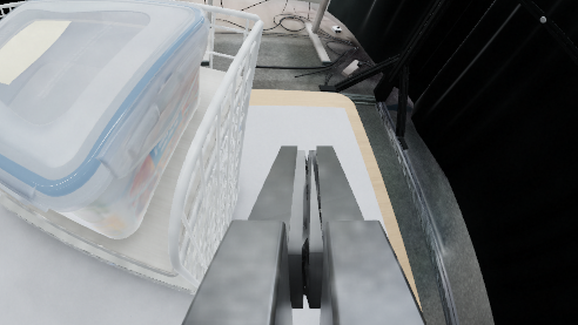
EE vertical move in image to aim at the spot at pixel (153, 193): down
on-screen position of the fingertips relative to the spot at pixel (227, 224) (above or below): above
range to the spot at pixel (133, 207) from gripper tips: 3.4 inches
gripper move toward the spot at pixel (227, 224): left 4.1 inches; down 6.7 inches; forward 7.7 inches
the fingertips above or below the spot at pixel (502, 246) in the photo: above
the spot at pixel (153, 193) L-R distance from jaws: left 3.3 inches
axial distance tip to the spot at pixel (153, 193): 1.6 inches
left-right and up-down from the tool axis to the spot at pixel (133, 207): left 3.2 inches; down 1.1 inches
